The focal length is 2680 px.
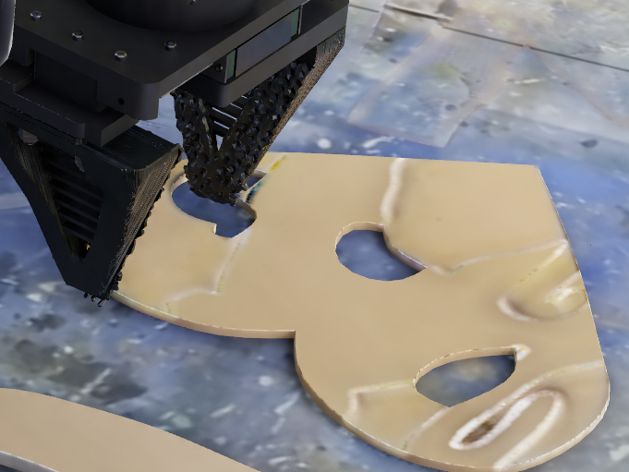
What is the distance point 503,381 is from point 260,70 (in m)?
0.128

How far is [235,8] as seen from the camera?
81.3cm

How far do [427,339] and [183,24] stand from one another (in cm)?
13.6

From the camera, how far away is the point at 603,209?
0.940 meters

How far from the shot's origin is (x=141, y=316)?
0.869m

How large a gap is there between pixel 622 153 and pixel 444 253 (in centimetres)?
10.1

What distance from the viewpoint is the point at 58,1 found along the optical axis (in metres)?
0.815

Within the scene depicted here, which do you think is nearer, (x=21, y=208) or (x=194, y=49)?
(x=194, y=49)

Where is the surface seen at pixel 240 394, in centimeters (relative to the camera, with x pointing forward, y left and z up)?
(84.1, 2.3, -5.0)

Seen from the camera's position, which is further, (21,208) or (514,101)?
(514,101)

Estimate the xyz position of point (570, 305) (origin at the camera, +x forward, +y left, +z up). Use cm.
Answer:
(88.6, -8.5, -2.3)

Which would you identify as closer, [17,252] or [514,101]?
[17,252]

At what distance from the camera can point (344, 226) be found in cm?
91.1

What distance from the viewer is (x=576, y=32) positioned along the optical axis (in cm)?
103.5

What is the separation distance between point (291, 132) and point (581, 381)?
166 mm

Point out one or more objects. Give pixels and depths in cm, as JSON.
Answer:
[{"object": "tan heart cutout", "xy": [462, 293], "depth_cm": 88.6}]

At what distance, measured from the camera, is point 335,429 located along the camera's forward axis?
0.831 m

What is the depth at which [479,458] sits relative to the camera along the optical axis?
0.819 m
